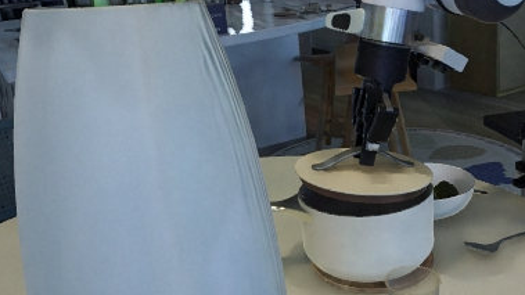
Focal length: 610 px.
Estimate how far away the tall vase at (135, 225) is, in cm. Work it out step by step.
Real span ≈ 16.9 cm
Opposite edges: (19, 236), (272, 213)
Span in pixels = √((272 − 19)² + (236 − 213)²) = 254 px
Depth = focal length × real span ÷ span in pixels = 610 × 16.9 ÷ 254 = 40.6 cm
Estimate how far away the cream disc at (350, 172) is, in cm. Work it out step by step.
Real span ≈ 19.6 cm
Opposite edges: (295, 167), (432, 181)
Span in pixels = √((432 − 295)² + (181 − 167)²) = 138 px
Depth = focal length × real span ÷ span in pixels = 610 × 19.6 ÷ 138 = 86.6 cm
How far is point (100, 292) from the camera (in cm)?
38.5
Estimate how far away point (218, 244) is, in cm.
38.8
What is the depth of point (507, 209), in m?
1.069
